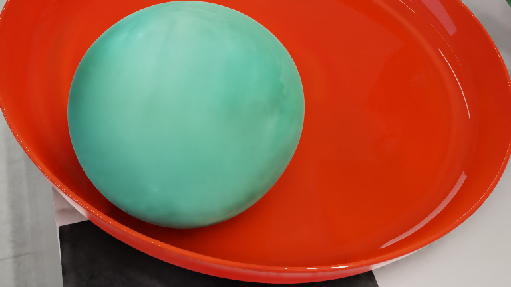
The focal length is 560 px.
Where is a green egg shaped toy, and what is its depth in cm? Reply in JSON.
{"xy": [180, 81], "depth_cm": 13.0}
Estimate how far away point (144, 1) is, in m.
0.23
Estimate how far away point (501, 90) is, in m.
0.21
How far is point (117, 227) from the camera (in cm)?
14.7
